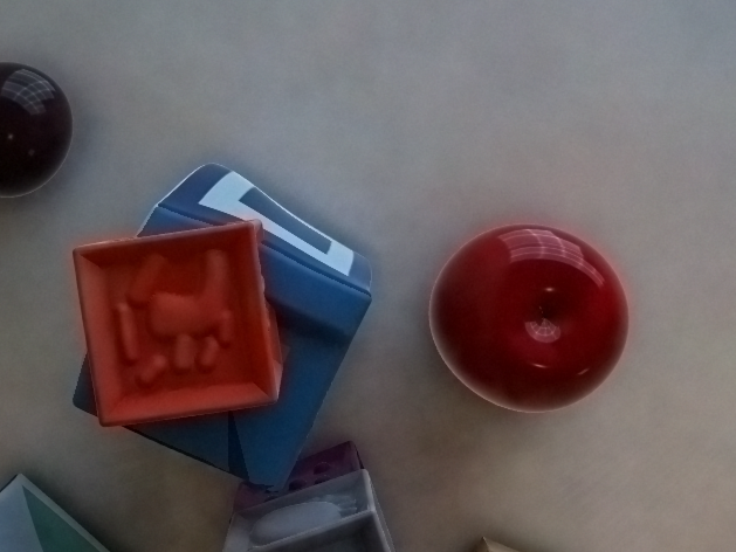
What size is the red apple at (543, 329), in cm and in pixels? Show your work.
True size ≈ 7.2 cm
Opposite edges: (461, 247), (600, 387)
Apparent size = √((600 - 461)² + (387 - 247)²) = 197 px
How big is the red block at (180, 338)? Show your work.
True size ≈ 5.4 cm
Opposite edges: (166, 234), (192, 416)
Apparent size = √((192 - 166)² + (416 - 234)²) = 184 px
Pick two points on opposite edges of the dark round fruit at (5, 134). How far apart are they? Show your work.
True size ≈ 5.4 cm
Opposite edges: (5, 62), (5, 197)
Apparent size = 197 - 62 = 135 px
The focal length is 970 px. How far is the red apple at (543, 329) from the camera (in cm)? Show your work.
Depth = focal length × true size / apparent size = 970 × 7.2 / 197 = 35.5 cm
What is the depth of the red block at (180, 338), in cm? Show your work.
Depth = focal length × true size / apparent size = 970 × 5.4 / 184 = 28.5 cm
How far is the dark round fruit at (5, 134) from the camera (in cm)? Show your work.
Depth = focal length × true size / apparent size = 970 × 5.4 / 135 = 38.8 cm
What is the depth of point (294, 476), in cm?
41.1
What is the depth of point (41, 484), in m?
0.421
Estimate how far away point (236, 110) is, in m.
0.419
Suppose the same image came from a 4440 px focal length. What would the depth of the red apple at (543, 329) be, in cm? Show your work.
Depth = focal length × true size / apparent size = 4440 × 7.2 / 197 = 162.3 cm
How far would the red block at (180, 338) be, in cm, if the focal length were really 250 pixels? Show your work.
Depth = focal length × true size / apparent size = 250 × 5.4 / 184 = 7.3 cm
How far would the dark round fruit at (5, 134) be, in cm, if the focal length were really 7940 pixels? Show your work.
Depth = focal length × true size / apparent size = 7940 × 5.4 / 135 = 317.6 cm
